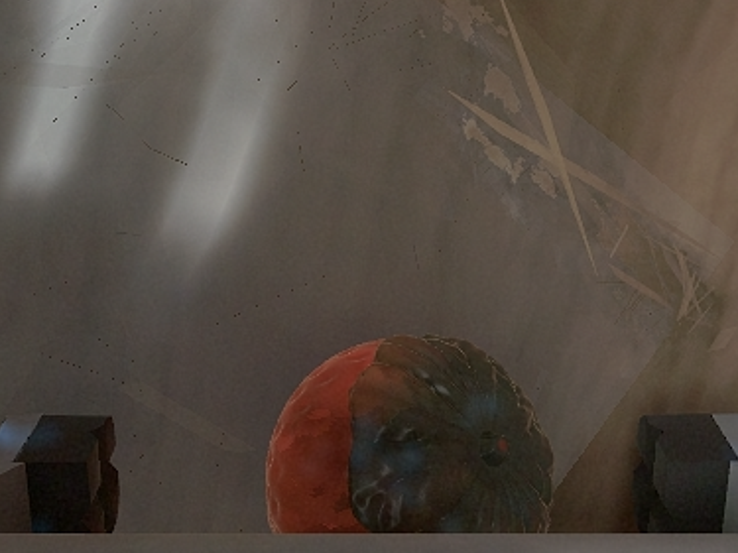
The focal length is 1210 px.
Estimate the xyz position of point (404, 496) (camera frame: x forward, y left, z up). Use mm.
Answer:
(160, -5, -29)

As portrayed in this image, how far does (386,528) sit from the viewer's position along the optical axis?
16.1 cm

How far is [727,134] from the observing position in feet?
0.619

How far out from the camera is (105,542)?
4.89 inches

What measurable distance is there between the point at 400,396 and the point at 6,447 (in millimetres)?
54

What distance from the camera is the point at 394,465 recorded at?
0.161m

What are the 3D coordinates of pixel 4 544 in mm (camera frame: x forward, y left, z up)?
(124, 37, -27)

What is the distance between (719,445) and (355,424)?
49mm

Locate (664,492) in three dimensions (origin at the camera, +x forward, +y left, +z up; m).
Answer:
(0.161, -0.039, -0.029)

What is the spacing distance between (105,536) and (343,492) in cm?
4.4

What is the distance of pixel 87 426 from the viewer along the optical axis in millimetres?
169

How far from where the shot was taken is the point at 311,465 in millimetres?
167

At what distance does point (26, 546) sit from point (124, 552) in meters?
0.011

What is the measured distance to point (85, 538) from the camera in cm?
12.5

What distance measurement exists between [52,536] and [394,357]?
0.060 metres

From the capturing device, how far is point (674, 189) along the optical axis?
191 mm

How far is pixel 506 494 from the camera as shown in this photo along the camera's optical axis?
168 mm

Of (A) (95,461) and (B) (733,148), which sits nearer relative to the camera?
(A) (95,461)

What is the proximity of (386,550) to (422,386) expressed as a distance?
48 mm

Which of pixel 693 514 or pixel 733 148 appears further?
pixel 733 148
